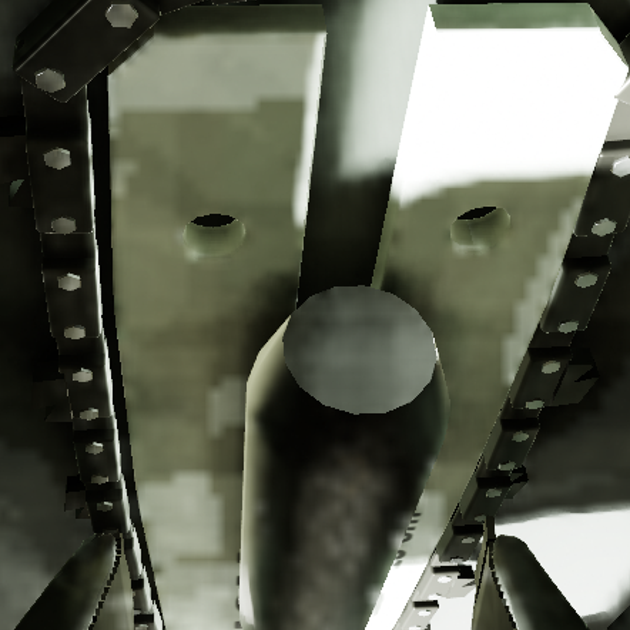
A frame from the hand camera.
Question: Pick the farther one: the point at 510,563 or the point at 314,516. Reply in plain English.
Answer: The point at 510,563 is further.

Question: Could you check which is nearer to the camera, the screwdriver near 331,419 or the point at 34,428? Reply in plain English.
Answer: That's the screwdriver near 331,419.

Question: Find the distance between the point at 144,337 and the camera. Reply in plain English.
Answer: 80 mm or so.

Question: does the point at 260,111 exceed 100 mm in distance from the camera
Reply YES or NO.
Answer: NO.

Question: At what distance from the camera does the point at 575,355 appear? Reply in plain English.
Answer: Roughly 90 mm.

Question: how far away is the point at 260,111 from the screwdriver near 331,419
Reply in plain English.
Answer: About 22 mm, straight-line.

